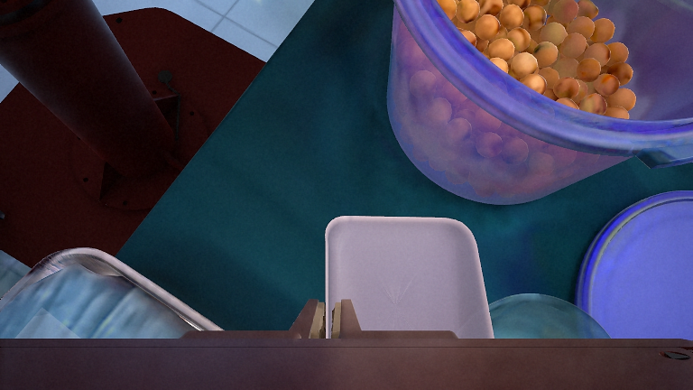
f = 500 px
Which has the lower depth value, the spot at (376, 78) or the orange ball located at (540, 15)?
The orange ball located at (540, 15).
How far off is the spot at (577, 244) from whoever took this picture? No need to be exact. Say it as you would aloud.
Thirty-nine centimetres.
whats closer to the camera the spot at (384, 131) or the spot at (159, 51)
The spot at (384, 131).
